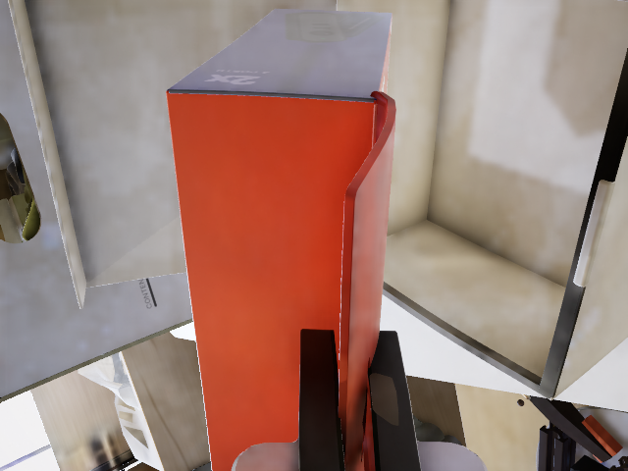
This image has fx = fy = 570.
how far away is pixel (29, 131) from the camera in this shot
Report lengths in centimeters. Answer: 42 centimeters
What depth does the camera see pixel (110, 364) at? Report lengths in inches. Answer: 63 inches
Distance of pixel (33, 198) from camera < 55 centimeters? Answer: yep
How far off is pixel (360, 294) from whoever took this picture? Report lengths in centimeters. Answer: 9 centimeters
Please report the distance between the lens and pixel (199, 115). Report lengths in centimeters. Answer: 11 centimeters
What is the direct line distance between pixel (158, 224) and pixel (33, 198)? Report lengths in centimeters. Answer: 19 centimeters
